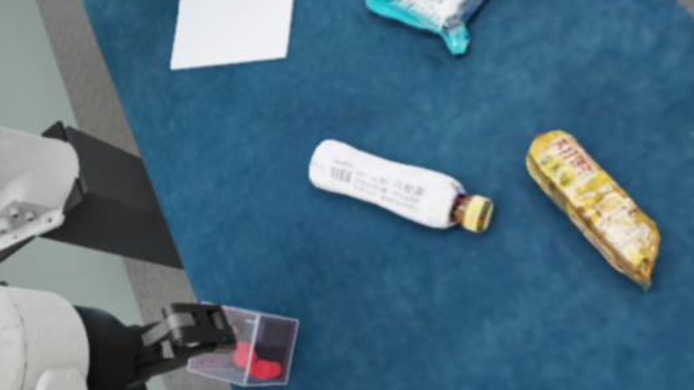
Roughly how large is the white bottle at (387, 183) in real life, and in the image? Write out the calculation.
Real span: about 20.0 cm
Edge pixels: (311, 158), (467, 210)
Apparent span = sqrt((467 - 311)^2 + (210 - 158)^2) = 164 px
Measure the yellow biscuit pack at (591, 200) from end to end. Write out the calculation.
Real span: about 17.0 cm
Edge pixels: (534, 139), (653, 266)
Apparent span = sqrt((653 - 534)^2 + (266 - 139)^2) = 174 px
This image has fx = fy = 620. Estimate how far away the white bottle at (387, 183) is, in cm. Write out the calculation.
Distance = focal length * real span / apparent span = 620 * 20.0 / 164 = 75.6 cm
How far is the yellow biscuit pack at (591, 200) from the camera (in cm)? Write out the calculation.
Distance = focal length * real span / apparent span = 620 * 17.0 / 174 = 60.6 cm
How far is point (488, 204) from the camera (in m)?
0.69
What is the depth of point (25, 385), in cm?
31.6
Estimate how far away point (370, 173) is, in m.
0.74
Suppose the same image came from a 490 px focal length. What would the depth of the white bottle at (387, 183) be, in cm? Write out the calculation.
Distance = focal length * real span / apparent span = 490 * 20.0 / 164 = 59.8 cm
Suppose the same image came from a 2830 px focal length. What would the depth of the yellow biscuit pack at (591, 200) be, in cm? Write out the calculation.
Distance = focal length * real span / apparent span = 2830 * 17.0 / 174 = 276.5 cm
